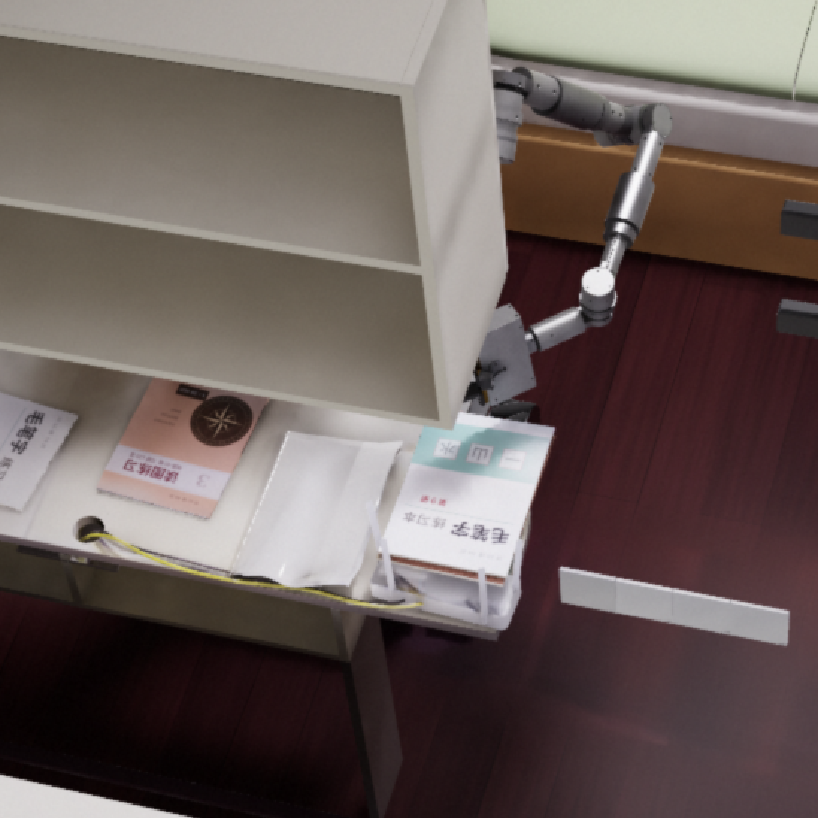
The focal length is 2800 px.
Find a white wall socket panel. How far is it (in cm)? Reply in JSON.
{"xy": [670, 612], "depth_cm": 423.3}
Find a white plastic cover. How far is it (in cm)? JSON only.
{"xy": [315, 523], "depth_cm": 459.2}
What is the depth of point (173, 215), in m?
3.817
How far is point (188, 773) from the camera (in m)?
5.222
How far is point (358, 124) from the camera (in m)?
3.882
